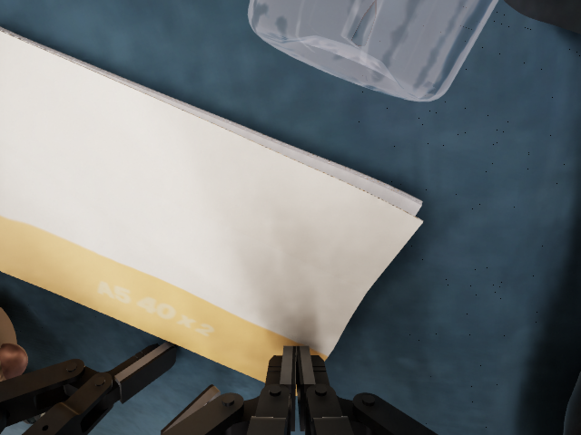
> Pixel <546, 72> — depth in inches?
4.1 inches
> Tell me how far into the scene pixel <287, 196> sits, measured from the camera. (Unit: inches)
5.4 inches
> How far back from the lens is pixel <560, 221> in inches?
4.9 inches
